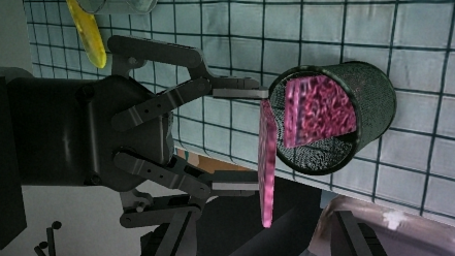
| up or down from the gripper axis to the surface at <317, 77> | up |
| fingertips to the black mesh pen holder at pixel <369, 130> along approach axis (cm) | 15.3 |
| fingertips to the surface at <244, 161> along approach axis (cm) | 31.7 |
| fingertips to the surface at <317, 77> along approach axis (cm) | 18.2 |
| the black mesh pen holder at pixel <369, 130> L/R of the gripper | right |
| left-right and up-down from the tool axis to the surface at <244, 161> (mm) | left: 25 / down: 89 |
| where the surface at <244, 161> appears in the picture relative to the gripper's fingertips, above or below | above |
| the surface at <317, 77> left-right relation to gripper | right |
